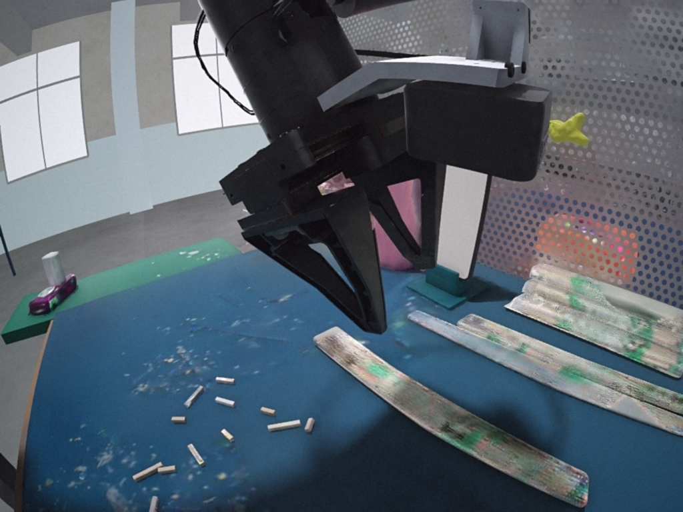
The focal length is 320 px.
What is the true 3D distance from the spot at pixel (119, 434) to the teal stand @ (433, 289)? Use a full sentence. The spot at pixel (119, 434) and the teal stand @ (433, 289) sit about 36.3 centimetres from each other.
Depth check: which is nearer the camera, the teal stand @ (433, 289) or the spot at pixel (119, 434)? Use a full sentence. Measured from the camera, the closer of the teal stand @ (433, 289) and the spot at pixel (119, 434) is the spot at pixel (119, 434).
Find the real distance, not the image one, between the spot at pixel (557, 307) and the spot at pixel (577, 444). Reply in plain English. Straight-line distance, the spot at pixel (557, 307) to the spot at pixel (577, 444): 17.8 centimetres.
